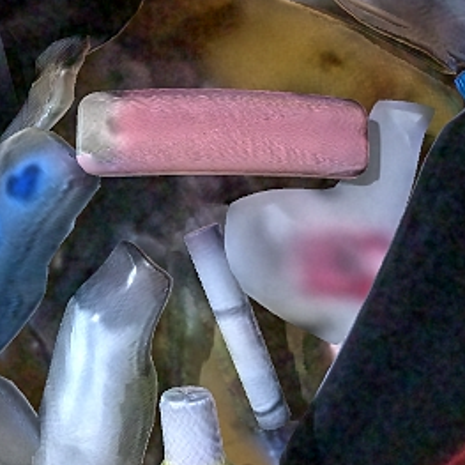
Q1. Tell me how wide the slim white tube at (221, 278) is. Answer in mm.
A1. 13 mm.

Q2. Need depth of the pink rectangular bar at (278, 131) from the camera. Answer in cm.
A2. 11.5 cm.

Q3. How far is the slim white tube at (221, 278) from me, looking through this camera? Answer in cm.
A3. 13.7 cm.

